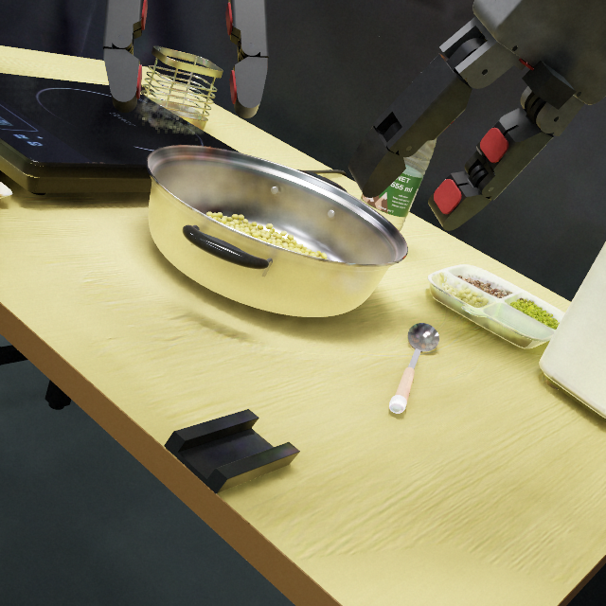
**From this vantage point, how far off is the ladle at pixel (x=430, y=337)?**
866mm

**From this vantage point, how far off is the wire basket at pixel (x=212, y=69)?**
1262mm

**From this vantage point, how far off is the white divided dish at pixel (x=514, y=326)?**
1003mm

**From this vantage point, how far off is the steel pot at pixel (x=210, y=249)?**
697mm

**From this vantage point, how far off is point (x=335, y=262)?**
746mm

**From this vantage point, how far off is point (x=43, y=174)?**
817mm

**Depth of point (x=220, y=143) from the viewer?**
1096mm

